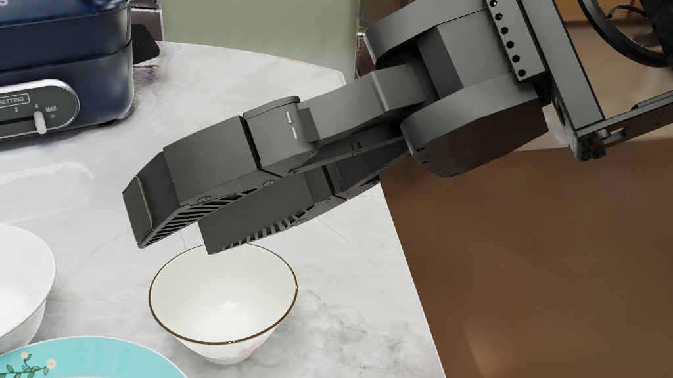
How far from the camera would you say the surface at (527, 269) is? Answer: The depth of the surface at (527, 269) is 1827 millimetres.
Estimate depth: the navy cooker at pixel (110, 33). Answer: Seen from the camera, the navy cooker at pixel (110, 33) lies at a depth of 795 millimetres.
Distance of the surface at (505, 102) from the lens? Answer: The photo places the surface at (505, 102) at a depth of 269 millimetres.
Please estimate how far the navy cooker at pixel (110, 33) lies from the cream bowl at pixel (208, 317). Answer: From the navy cooker at pixel (110, 33) to the cream bowl at pixel (208, 317) it is 369 millimetres.
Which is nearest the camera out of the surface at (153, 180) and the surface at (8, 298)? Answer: For the surface at (153, 180) versus the surface at (8, 298), closer to the camera is the surface at (153, 180).
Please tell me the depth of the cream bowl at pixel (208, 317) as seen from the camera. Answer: The estimated depth of the cream bowl at pixel (208, 317) from the camera is 601 millimetres.
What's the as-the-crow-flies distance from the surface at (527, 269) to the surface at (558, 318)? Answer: The segment joining the surface at (527, 269) and the surface at (558, 318) has a length of 174 millimetres.
